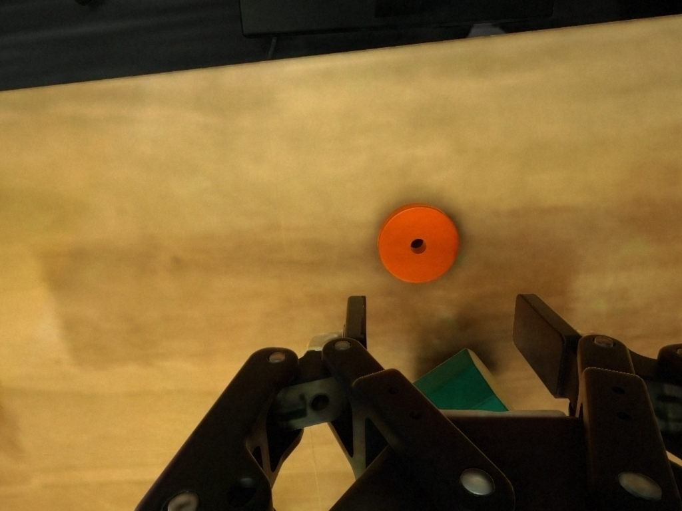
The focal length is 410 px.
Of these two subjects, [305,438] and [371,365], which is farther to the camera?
[305,438]

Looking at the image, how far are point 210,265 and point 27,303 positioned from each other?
0.341 ft

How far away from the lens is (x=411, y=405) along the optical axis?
85 millimetres

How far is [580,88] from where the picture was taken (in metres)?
0.174

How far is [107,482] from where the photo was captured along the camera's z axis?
9.89 inches

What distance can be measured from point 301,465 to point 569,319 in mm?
171

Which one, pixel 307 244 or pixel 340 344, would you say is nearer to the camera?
pixel 340 344

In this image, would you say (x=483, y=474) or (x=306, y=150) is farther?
(x=306, y=150)

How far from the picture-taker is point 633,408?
3.23 inches

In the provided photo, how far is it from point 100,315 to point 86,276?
0.073ft

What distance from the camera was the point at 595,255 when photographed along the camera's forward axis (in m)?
0.195

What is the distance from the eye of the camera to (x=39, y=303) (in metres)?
0.216

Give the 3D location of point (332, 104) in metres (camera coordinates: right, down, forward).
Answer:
(-0.004, -0.067, 0.180)

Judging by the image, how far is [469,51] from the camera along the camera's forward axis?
6.75 inches

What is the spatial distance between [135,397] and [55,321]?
0.197 ft

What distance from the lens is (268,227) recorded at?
198 millimetres

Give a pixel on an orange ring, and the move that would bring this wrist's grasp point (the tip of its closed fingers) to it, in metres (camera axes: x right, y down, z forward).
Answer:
(405, 229), offset (-0.010, -0.035, 0.018)

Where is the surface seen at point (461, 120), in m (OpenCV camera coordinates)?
(0.053, -0.060, 0.180)
